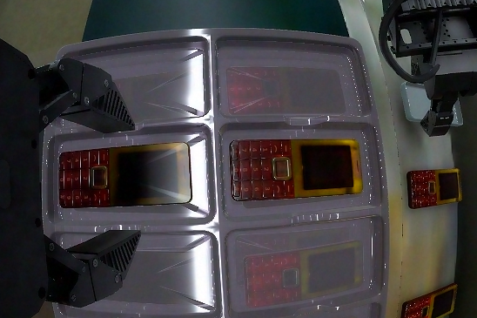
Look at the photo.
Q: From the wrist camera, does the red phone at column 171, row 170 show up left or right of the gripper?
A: Right.
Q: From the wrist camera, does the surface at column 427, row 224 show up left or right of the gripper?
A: Right.
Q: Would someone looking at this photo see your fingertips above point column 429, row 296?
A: Yes.
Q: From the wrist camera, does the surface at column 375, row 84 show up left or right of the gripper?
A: Right.
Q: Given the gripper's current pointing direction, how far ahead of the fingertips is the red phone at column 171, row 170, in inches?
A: 1.1 inches.
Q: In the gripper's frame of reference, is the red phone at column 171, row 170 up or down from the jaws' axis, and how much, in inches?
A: Up by 0.4 inches.
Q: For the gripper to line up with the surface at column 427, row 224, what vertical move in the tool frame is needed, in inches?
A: Down by 2.9 inches.
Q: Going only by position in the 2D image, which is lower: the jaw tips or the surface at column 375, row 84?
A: The jaw tips.
